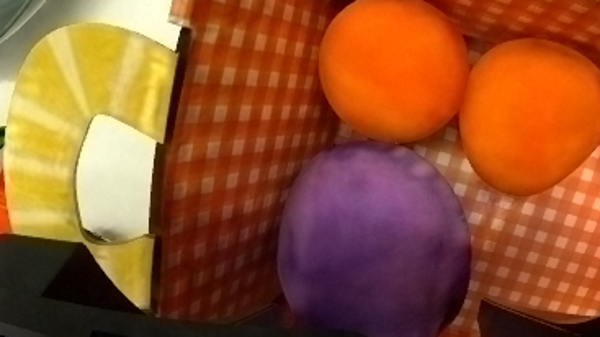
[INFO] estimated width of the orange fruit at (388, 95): 50 millimeters.
